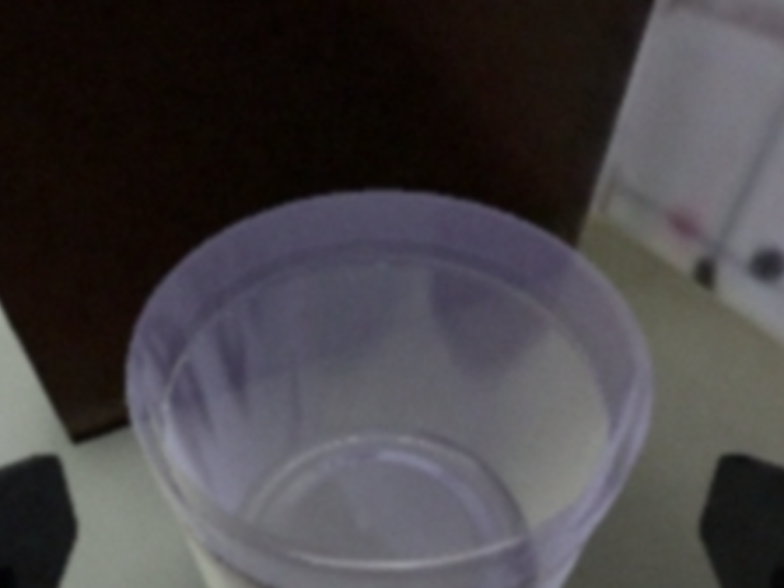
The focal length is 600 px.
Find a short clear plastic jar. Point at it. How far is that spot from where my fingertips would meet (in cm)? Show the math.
Where the fingertips would meet: at (389, 493), depth: about 8.5 cm
Short clear plastic jar: at (383, 442), depth: about 8.0 cm
Ahead = object depth - fingertip depth = 8.0 - 8.5 = -0.5 cm
Right of the fingertips: about -0.1 cm
Down from the fingertips: about -0.8 cm
Straight-line distance = sqrt(ahead^2 + right^2 + down^2) = sqrt((-0.5)^2 + (-0.1)^2 + (-0.8)^2) = 0.9 cm
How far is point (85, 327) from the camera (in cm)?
15.5
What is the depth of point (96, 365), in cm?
16.4
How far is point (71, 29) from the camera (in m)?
0.11
